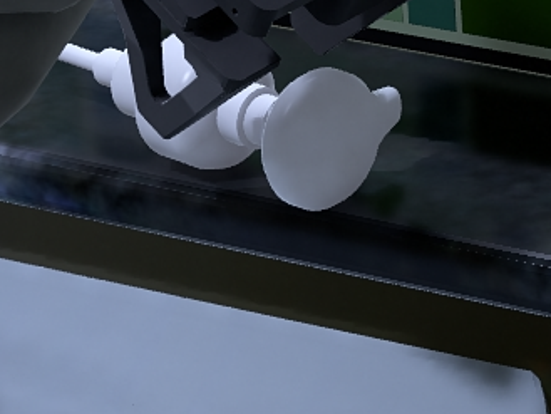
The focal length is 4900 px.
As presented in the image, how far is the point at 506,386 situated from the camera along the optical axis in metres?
1.504

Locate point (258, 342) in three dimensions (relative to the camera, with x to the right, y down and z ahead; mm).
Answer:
(-5, 43, 1549)

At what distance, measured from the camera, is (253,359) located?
154.7 centimetres

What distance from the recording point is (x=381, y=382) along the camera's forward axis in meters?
1.523

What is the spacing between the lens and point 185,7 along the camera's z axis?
143.2cm

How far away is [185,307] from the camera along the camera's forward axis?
1566 mm

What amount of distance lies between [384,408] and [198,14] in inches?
6.18

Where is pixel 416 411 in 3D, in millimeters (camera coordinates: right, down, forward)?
(43, 63, 1513)

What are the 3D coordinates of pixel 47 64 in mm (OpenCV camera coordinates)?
(-52, -32, 1118)

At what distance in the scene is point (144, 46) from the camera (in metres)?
1.480

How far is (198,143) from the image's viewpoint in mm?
1525

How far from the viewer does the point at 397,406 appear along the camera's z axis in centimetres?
151.7

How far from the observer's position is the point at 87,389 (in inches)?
61.72
